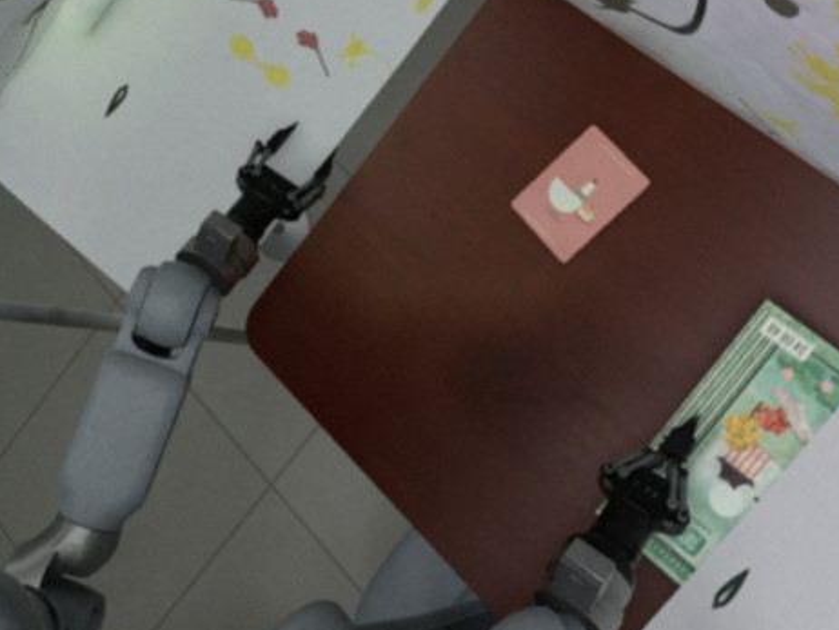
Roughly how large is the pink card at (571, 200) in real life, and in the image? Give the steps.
Real size ~ 13.3 cm
Edges: (537, 233), (622, 153)
Apparent size = sqrt((622 - 537)**2 + (233 - 153)**2) = 117 px
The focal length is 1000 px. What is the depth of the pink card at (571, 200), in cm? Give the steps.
Distance from the camera = focal length * real size / apparent size = 1000 * 13.3 / 117 = 113.7 cm
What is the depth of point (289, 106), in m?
1.283
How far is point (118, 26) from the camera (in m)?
1.326
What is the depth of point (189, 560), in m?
2.146
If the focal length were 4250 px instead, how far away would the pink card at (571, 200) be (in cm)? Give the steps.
Distance from the camera = focal length * real size / apparent size = 4250 * 13.3 / 117 = 483.1 cm
